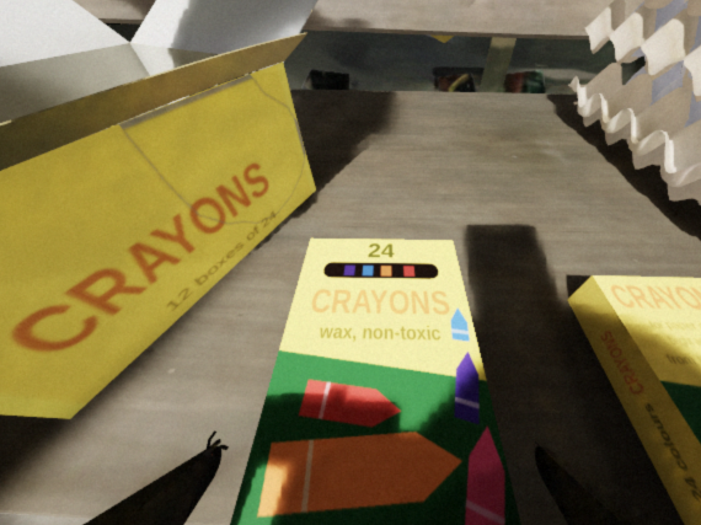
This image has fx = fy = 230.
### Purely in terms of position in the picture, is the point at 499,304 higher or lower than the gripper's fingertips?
higher

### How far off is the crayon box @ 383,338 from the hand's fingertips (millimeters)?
28

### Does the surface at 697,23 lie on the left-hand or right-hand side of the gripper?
right

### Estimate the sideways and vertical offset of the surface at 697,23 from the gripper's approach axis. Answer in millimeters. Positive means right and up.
[258, 247]

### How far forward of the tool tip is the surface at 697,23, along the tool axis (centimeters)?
9

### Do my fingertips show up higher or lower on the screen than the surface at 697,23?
lower

